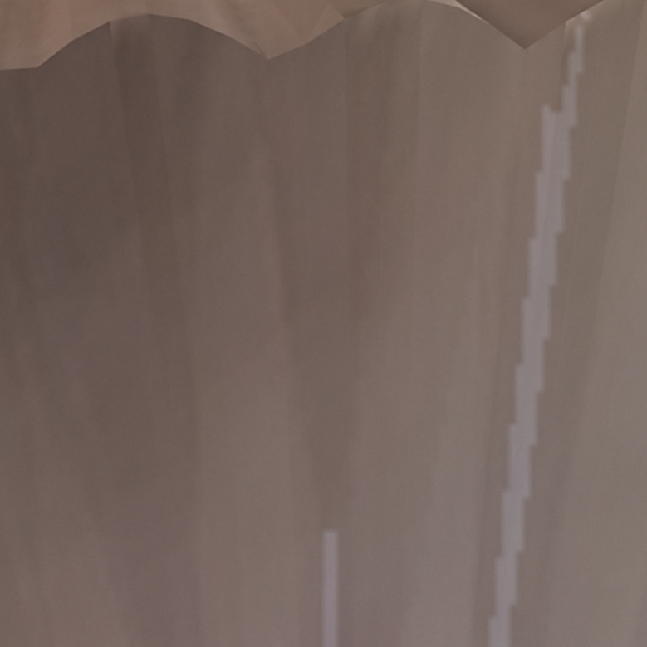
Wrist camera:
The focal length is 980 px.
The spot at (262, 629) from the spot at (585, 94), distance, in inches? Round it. 1 in.
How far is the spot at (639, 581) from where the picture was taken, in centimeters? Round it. 4 cm.
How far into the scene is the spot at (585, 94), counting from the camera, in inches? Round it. 1 in.
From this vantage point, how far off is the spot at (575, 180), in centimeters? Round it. 3 cm.
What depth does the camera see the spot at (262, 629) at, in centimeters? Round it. 4 cm.
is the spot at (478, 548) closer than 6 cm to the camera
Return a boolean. True
